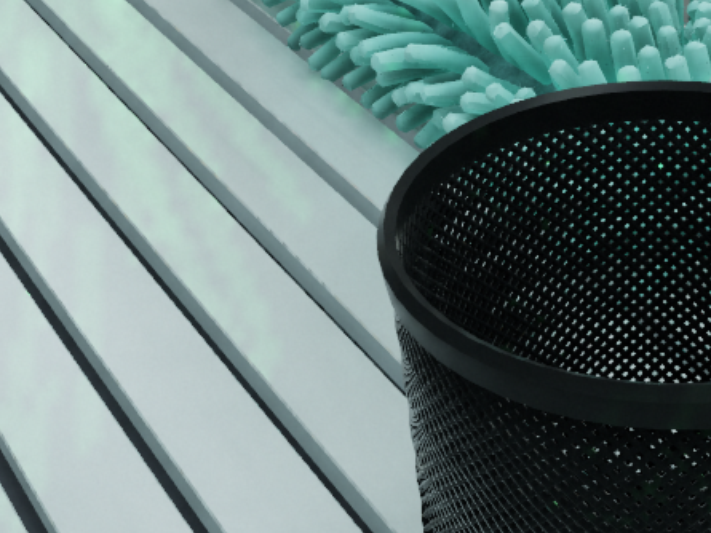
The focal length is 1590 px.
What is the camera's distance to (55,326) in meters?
0.412

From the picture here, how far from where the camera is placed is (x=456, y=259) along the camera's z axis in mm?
271

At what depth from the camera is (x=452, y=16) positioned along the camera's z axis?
1.483ft

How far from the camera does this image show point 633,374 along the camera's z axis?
11.86 inches

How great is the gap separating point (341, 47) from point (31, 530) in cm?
18.6

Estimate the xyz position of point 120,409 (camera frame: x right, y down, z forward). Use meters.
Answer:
(-0.056, 0.034, 0.381)

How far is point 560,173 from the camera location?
0.909 ft

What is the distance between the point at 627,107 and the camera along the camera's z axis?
0.272 metres

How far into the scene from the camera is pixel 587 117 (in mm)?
272

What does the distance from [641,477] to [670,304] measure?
0.277ft

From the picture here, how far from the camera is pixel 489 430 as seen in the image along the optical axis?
221 millimetres

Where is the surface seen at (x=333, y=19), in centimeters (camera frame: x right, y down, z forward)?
(-0.7, -7.5, 48.2)

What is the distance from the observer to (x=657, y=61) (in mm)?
391

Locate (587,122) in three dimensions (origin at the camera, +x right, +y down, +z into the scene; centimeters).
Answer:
(4.0, -2.5, 27.3)
